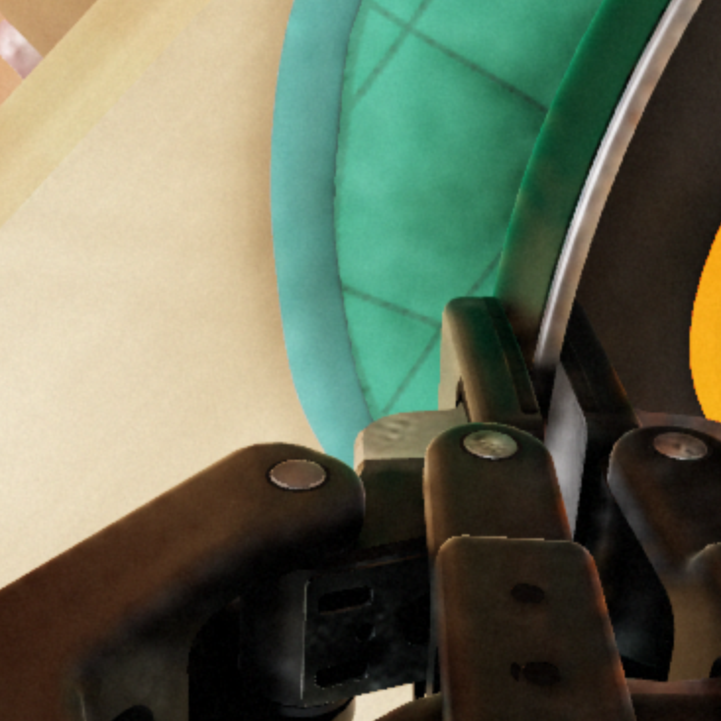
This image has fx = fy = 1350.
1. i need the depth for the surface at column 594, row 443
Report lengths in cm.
13.5 centimeters
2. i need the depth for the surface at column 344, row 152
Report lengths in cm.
19.1 centimeters
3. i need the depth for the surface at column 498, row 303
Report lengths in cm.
16.3 centimeters
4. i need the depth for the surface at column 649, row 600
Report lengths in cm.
12.8 centimeters
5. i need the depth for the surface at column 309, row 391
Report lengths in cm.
20.5 centimeters
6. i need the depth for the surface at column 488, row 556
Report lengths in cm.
10.0 centimeters
